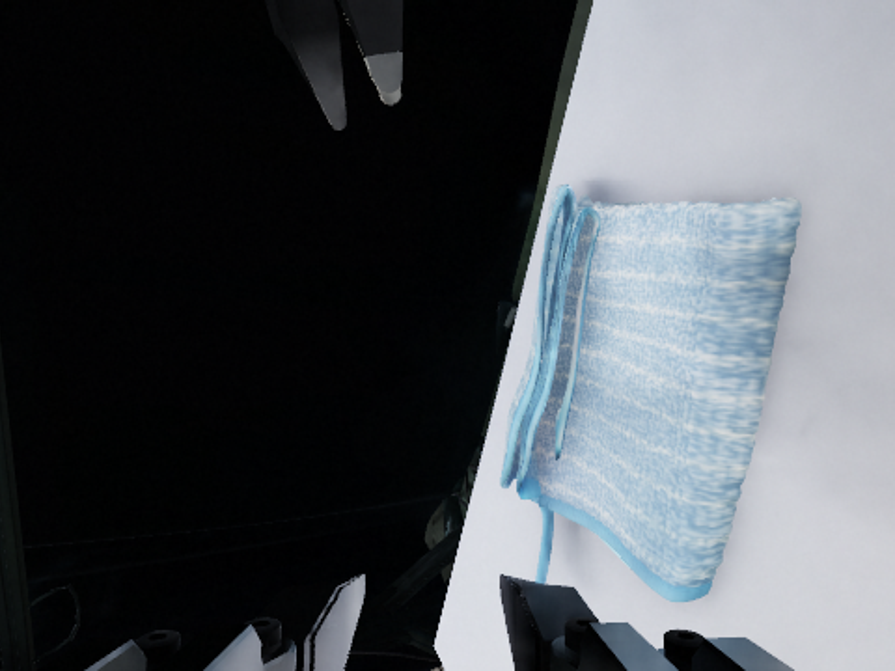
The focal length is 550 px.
- What's nearer the fingertips, the surface at (761, 588) or the surface at (830, 73)?
- the surface at (761, 588)
- How far are the gripper fingertips from the surface at (705, 420) in inches? Round it.
- 5 in
